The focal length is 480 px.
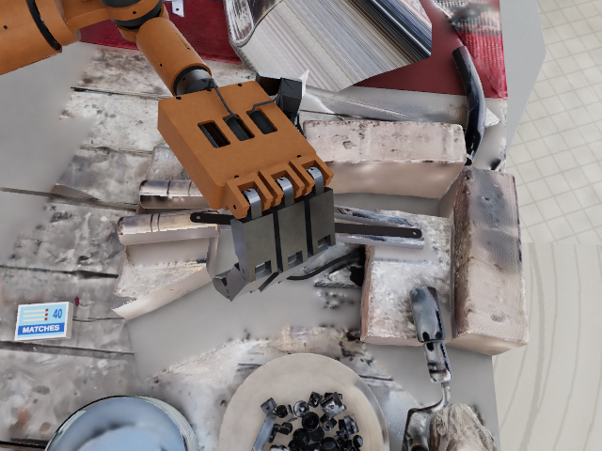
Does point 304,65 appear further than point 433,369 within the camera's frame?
Yes

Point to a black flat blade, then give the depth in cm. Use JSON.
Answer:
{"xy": [372, 229], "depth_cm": 63.0}

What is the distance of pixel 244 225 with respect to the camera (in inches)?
16.93

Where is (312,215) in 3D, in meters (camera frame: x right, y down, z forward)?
(0.012, -0.010, 0.477)

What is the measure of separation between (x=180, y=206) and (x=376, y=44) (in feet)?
1.242

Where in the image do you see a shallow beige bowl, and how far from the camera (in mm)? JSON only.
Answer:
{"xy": [290, 369], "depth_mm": 626}

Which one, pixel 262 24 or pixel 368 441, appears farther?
pixel 262 24

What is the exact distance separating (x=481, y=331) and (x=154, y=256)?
0.412 m

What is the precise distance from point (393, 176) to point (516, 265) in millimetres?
200

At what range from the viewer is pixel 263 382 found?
2.032 feet

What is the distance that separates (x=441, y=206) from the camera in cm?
72.8

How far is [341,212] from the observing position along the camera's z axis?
0.637 m

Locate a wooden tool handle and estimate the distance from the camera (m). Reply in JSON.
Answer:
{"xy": [167, 226], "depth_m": 0.605}

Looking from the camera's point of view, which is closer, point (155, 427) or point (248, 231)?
point (248, 231)

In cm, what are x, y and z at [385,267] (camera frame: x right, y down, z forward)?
(11.1, 5.5, 63.7)

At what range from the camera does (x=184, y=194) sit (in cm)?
61.9

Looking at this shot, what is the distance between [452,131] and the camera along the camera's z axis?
0.661m

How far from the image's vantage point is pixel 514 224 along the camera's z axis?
614 millimetres

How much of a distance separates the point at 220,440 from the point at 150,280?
0.213 m

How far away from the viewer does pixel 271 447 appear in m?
0.600
